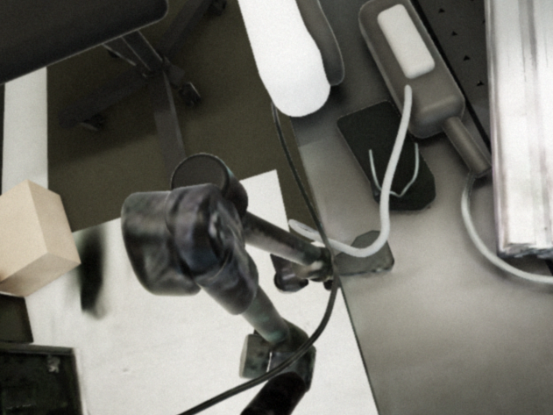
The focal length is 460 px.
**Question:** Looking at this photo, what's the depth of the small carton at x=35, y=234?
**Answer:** 3.8 feet

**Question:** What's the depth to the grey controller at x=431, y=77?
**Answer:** 1.1 feet

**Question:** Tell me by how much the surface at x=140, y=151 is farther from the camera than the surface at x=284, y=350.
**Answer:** 3.4 feet

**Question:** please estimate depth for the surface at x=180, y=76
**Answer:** 4.2 feet

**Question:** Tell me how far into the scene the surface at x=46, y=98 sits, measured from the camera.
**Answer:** 4.9 feet

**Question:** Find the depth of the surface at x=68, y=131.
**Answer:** 4.7 feet

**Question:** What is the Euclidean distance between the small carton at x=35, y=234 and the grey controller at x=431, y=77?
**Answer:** 3.7 feet

